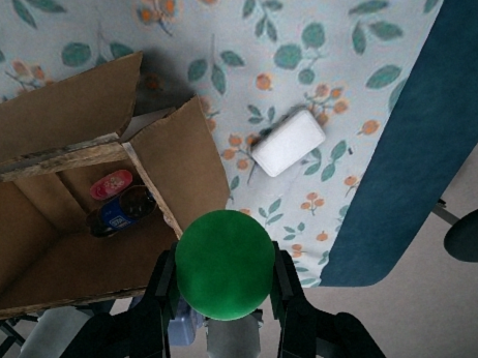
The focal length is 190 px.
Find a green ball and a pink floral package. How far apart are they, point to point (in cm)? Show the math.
Green ball: pixel (212, 258), depth ≈ 9.4 cm
Pink floral package: pixel (101, 191), depth ≈ 32.7 cm
Gap across the image ≈ 20.7 cm
Depth gap = 32.7 - 9.4 = 23.3 cm
Total distance = √(gap across the image² + depth gap²) = √(20.7² + 23.3²) = 31.2 cm
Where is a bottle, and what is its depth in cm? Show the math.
Location: (106, 218)
Edges: (111, 199), (128, 226)
Apparent size = √((128 - 111)² + (226 - 199)²) = 32 px
True size ≈ 5.4 cm
Distance = focal length · true size / apparent size = 190 · 5.4 / 32 = 32.1 cm
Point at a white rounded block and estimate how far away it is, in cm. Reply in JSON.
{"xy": [294, 137], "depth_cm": 30.0}
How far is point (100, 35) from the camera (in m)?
0.256
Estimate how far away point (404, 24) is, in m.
0.249
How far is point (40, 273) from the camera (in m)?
0.328
